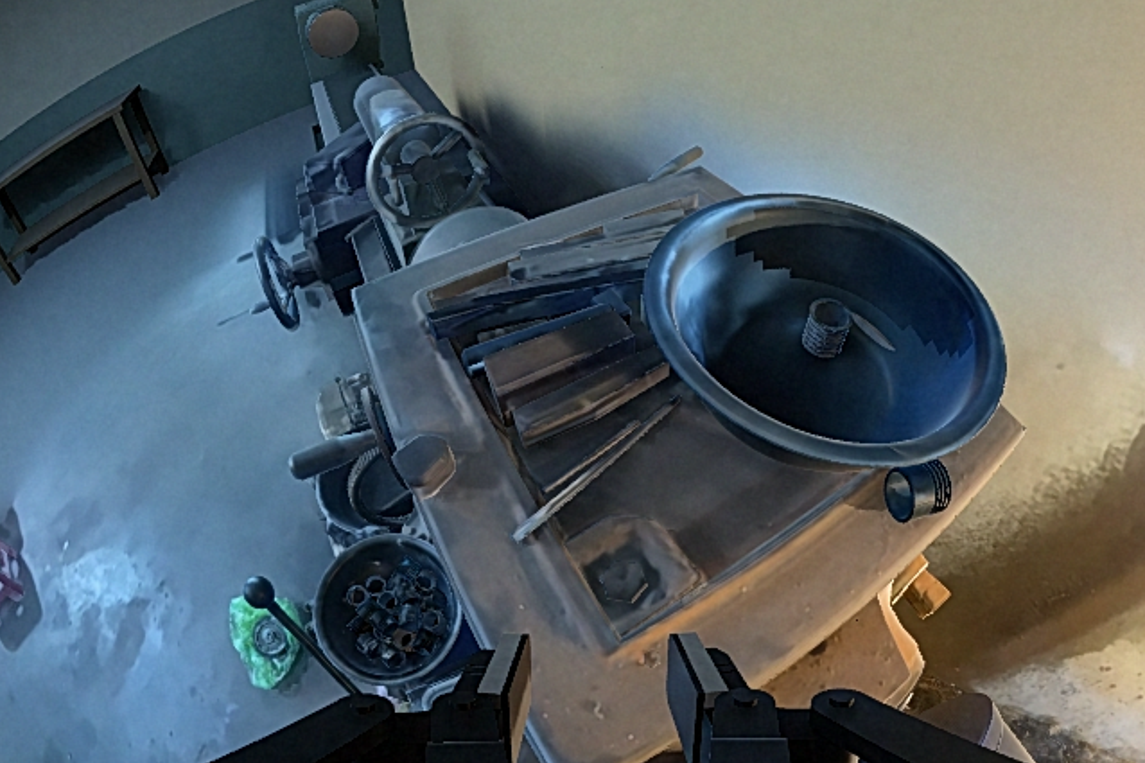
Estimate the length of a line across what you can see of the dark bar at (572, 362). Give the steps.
True size ≈ 8.4 cm
Edges: (493, 393), (635, 339)
Size in the image = √((635 - 493)² + (393 - 339)²) = 152 px
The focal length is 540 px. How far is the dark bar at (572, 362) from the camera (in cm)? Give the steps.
Depth = focal length × true size / size in the image = 540 × 8.4 / 152 = 29.8 cm
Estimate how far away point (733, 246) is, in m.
0.330
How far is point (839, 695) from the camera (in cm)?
8.0
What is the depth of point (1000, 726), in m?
0.179
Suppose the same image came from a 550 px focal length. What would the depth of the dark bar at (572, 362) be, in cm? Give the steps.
Depth = focal length × true size / size in the image = 550 × 8.4 / 152 = 30.4 cm
